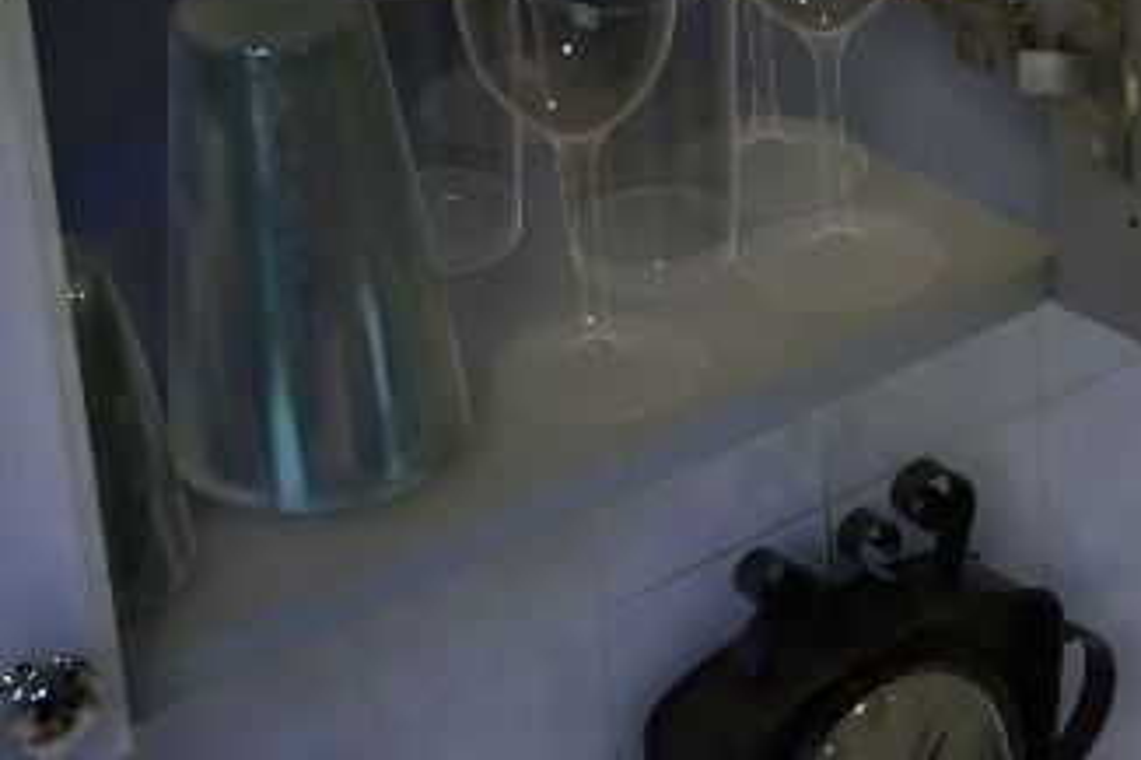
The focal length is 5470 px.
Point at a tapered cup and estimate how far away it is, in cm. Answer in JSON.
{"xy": [274, 85], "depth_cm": 158.0}
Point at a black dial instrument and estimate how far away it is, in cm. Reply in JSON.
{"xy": [957, 635], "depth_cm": 216.2}
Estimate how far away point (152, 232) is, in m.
1.798
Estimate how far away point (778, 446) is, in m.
2.122
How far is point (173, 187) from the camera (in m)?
1.614
